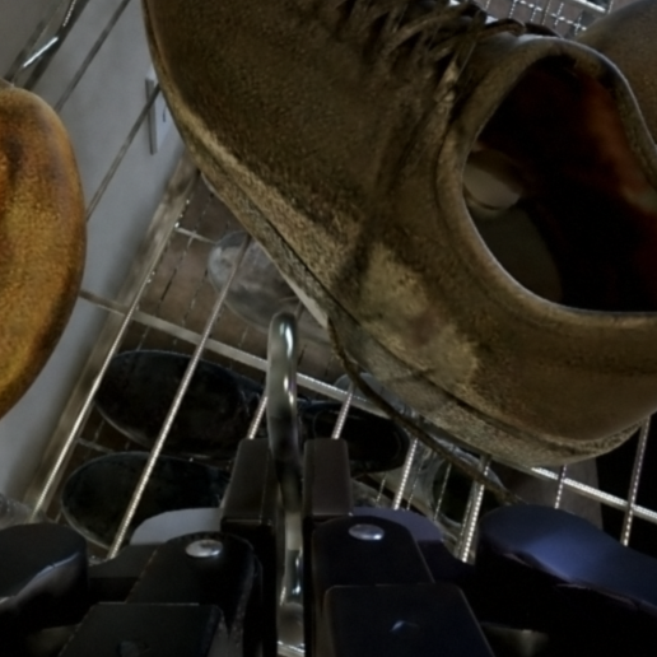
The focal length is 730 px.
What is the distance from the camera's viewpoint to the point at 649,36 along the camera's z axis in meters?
0.29

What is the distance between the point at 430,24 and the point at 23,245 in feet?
0.47

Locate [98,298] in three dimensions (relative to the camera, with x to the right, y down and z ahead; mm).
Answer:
(-88, -11, 277)

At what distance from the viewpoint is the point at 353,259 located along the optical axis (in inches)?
9.54

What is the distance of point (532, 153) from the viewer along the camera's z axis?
28.8 cm

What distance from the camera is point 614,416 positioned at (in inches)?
9.21

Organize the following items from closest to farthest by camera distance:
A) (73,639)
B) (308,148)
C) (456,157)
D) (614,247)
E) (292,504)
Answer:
(73,639), (292,504), (456,157), (308,148), (614,247)

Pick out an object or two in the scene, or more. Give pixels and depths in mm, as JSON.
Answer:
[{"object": "brown shoe", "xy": [334, 99], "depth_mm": 241}, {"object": "yellow brown banana", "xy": [9, 274], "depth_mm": 215}]

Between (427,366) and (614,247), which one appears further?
(614,247)

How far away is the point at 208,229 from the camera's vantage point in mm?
927

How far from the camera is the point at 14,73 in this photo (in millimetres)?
292

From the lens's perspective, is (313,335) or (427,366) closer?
(427,366)

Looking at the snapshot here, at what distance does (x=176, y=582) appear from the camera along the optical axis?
0.08m

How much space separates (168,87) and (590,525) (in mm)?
252

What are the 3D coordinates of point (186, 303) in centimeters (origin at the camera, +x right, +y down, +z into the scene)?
(-17.4, -3.0, 88.9)

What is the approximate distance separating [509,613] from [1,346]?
17.5 cm

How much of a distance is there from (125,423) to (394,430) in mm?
239

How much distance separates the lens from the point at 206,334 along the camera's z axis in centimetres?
27.8
